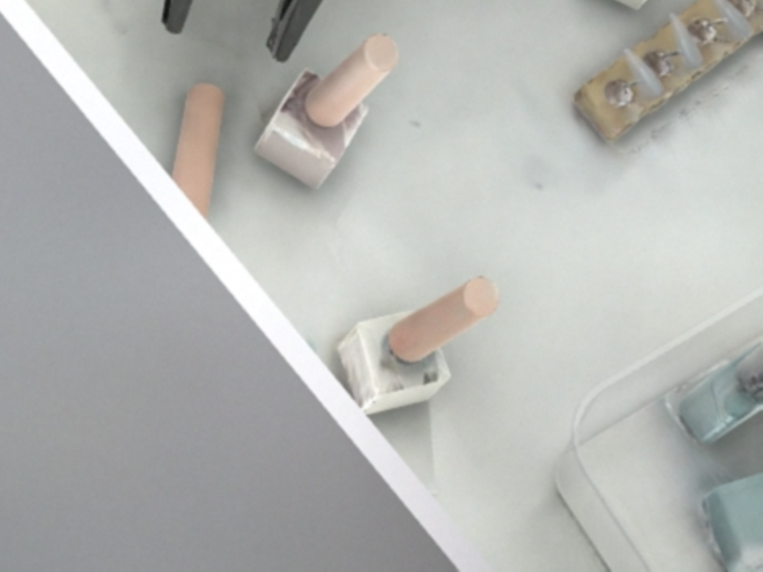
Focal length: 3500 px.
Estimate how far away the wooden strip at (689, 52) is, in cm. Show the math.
Physical size ≈ 2.4 cm
Edges: (666, 24), (705, 72)
Size in the image = √((705 - 666)² + (72 - 24)²) = 62 px
Distance from the camera = focal length · physical size / size in the image = 3500 · 2.4 / 62 = 135.5 cm
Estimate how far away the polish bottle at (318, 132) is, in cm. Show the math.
Physical size ≈ 2.8 cm
Edges: (278, 108), (344, 149)
Size in the image = √((344 - 278)² + (149 - 108)²) = 78 px
Distance from the camera = focal length · physical size / size in the image = 3500 · 2.8 / 78 = 125.6 cm
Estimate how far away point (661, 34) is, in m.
1.332
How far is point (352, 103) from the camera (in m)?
1.234
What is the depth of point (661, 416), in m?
1.283
